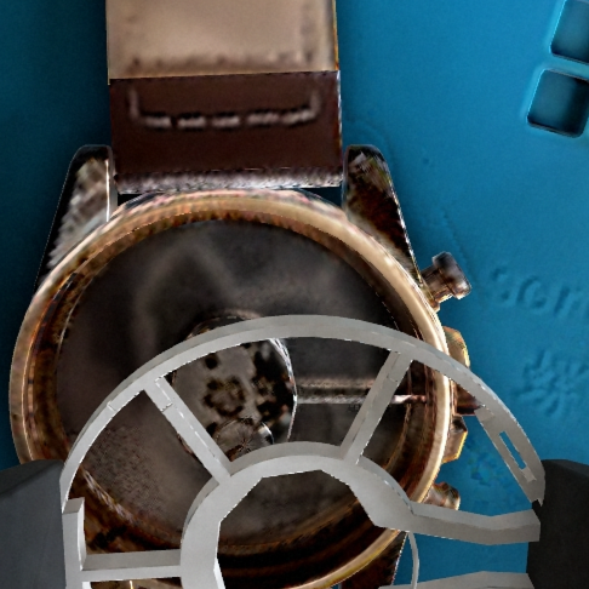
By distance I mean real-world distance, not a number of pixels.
Pixel (38, 95) from pixel (487, 529), distance?
~6.5 centimeters
Can you tell how far pixel (384, 377) is from the camera?
~7.7 centimeters
Is pixel (38, 41) out past 5.1 centimeters from the camera? Return a boolean.
true
What is the true 3D distance from pixel (384, 377) to pixel (301, 382)?
~2.8 centimeters
Pixel (213, 159) to pixel (95, 200), how far?
~1.3 centimeters
From the camera, how far is pixel (95, 200)?
~9.2 centimeters
